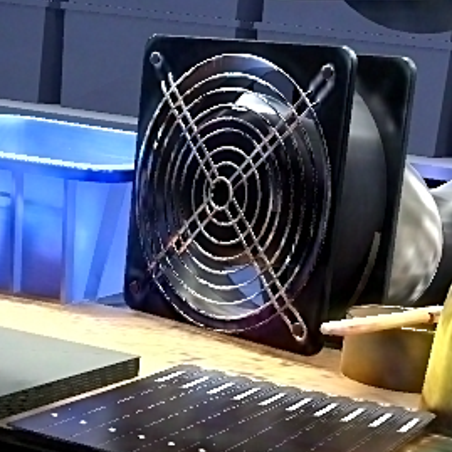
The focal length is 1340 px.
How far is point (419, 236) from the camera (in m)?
0.770
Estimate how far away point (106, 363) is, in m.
0.618
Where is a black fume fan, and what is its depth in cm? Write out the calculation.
Position in the image: (283, 254)
Edges: (245, 340), (283, 42)
Apparent span = sqrt((283 - 245)**2 + (340 - 42)**2) = 300 px
Physical span ~ 16.3 cm
Depth = focal length * physical span / apparent span = 1340 * 16.3 / 300 = 72.8 cm
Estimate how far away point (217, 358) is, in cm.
70.8
